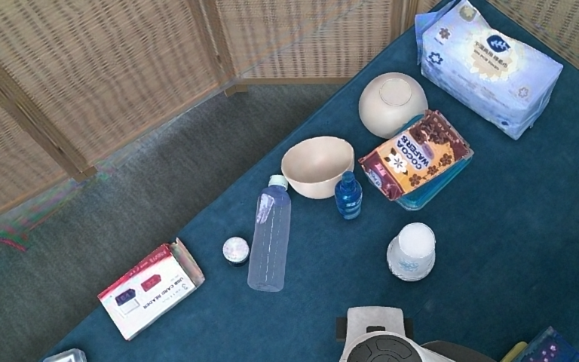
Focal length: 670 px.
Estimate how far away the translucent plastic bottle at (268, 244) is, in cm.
103.0
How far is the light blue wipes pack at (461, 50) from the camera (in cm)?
109.4
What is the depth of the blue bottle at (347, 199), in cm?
103.1
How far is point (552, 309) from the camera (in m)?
1.012
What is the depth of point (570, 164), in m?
1.093
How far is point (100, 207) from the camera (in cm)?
193.6
